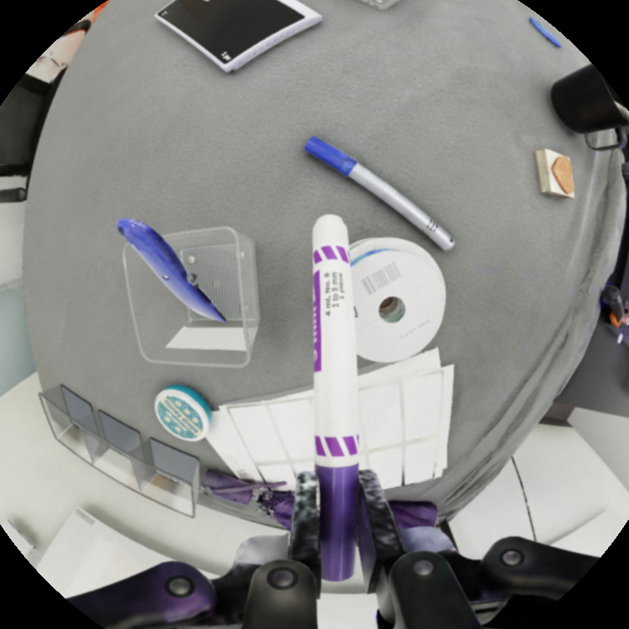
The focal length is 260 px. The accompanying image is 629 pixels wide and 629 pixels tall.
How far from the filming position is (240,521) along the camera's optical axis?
370 mm

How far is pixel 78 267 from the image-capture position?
239 mm

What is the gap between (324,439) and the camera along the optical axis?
0.072 m

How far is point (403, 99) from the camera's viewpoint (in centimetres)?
17.9

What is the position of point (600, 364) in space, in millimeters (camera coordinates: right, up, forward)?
(527, -92, 260)

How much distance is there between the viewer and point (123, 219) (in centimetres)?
12.6

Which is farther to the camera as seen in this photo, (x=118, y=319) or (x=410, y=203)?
(x=118, y=319)

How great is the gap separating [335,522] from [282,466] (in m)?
0.295

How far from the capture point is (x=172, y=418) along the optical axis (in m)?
0.270

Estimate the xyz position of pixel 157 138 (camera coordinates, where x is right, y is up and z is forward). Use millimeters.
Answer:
(-166, 186, 194)

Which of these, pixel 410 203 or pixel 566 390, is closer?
pixel 410 203

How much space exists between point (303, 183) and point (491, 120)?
0.734ft

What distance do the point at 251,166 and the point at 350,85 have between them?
127 millimetres

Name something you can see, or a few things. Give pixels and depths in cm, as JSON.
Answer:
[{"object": "white ribbon spool", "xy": [379, 329], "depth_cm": 18.1}, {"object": "blue box cutter", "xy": [157, 259], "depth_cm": 15.3}, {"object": "clear divided tray", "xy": [73, 415], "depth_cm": 26.0}]

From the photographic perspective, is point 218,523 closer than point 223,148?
No

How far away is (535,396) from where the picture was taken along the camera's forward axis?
26.6 cm

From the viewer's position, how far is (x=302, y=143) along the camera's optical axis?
20.0 centimetres

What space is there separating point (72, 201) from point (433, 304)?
43.0 centimetres
